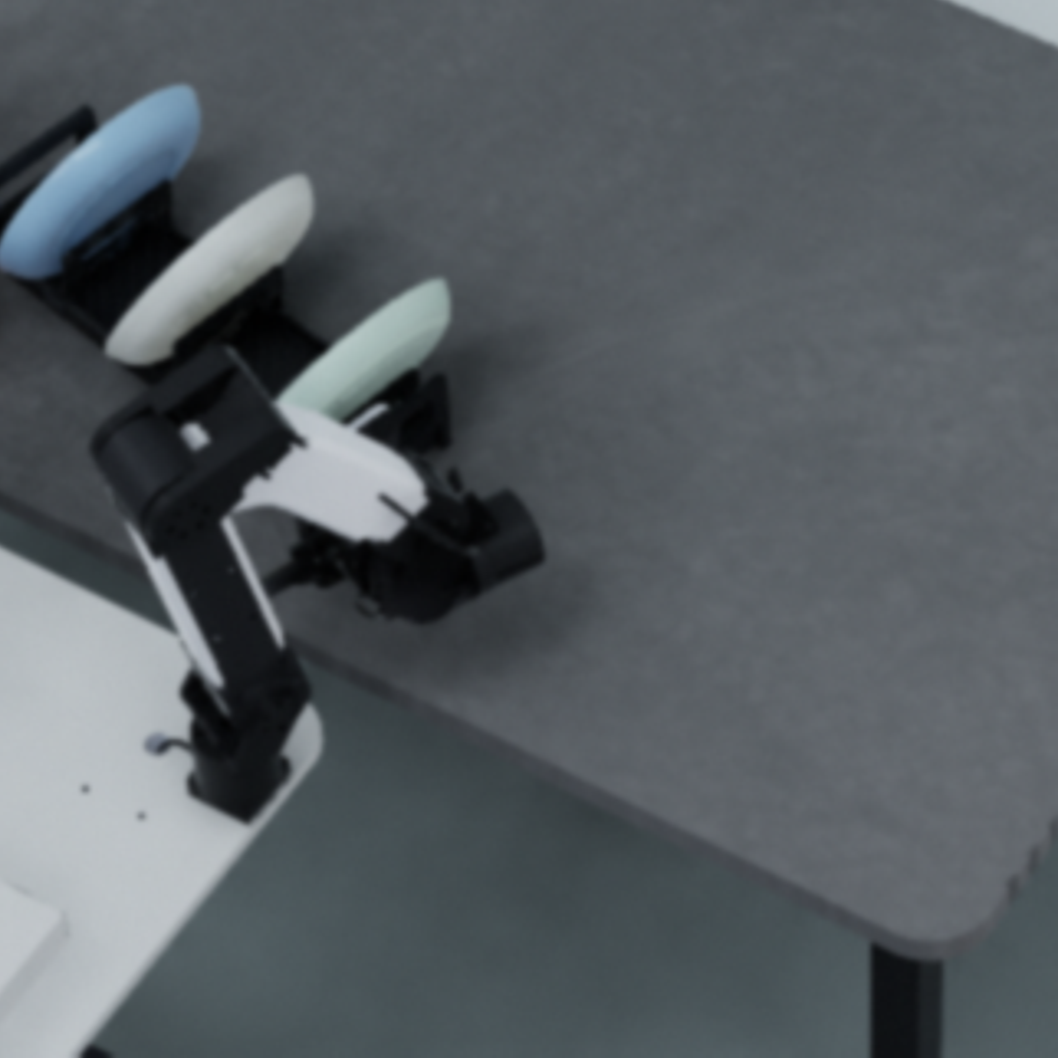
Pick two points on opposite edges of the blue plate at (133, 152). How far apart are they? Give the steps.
Actual size ≈ 18.9 cm
Edge pixels: (0, 265), (197, 103)
Size in pixels = √((197 - 0)² + (265 - 103)²) = 255 px
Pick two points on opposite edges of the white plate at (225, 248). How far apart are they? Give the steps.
Actual size ≈ 19.0 cm
Edge pixels: (113, 357), (311, 189)
Size in pixels = √((311 - 113)² + (357 - 189)²) = 260 px
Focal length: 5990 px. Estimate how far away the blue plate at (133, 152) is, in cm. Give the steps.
Depth = focal length × actual size / size in pixels = 5990 × 18.9 / 255 = 444.0 cm
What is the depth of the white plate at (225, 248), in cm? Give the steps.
Depth = focal length × actual size / size in pixels = 5990 × 19.0 / 260 = 437.7 cm
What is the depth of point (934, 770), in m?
4.20
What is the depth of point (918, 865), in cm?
415.3
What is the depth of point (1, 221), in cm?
454.3
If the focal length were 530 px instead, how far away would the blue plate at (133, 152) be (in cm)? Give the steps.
Depth = focal length × actual size / size in pixels = 530 × 18.9 / 255 = 39.3 cm
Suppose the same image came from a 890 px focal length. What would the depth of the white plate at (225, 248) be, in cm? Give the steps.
Depth = focal length × actual size / size in pixels = 890 × 19.0 / 260 = 65.0 cm
